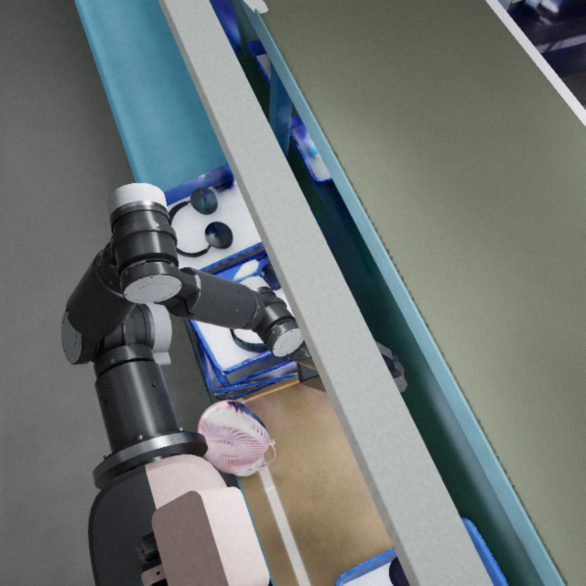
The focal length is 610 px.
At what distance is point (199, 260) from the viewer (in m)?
1.420

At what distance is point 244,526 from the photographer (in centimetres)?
62.6

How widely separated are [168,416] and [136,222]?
31.2 cm

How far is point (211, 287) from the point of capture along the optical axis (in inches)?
31.10

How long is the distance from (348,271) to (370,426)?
107.6 centimetres

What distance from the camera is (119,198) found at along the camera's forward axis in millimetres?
762

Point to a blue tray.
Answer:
(294, 121)

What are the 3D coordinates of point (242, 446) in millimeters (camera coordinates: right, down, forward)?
(-104, 313, 1251)

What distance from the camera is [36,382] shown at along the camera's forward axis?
2.183 m

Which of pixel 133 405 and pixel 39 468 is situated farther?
pixel 39 468

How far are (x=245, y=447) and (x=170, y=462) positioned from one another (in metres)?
0.461

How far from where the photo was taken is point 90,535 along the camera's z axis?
762mm

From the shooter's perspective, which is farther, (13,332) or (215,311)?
(13,332)

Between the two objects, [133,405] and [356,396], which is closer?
[356,396]

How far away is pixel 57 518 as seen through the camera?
1.974 meters

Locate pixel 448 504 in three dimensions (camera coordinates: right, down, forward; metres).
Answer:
(0.118, 0.160, 0.465)

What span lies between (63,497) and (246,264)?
1164 millimetres

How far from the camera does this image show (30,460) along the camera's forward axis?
2.057 m
